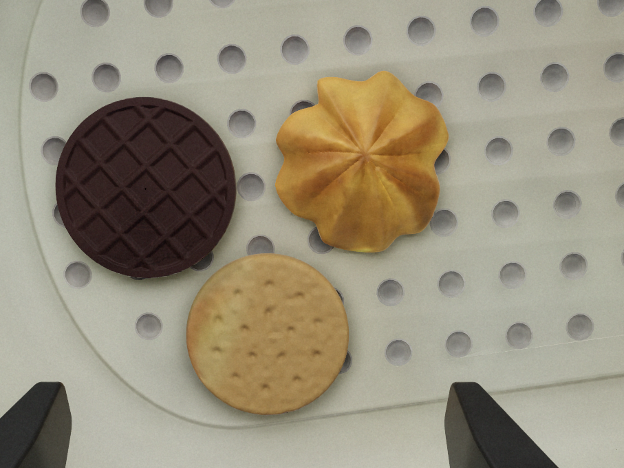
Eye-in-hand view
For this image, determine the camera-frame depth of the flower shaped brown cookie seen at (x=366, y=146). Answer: roughly 18 centimetres
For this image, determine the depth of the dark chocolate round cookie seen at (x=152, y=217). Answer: roughly 19 centimetres
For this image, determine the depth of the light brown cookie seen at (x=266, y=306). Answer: roughly 19 centimetres
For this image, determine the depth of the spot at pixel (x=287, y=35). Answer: roughly 19 centimetres
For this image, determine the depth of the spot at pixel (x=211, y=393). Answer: roughly 20 centimetres
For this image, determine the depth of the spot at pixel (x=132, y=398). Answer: roughly 20 centimetres
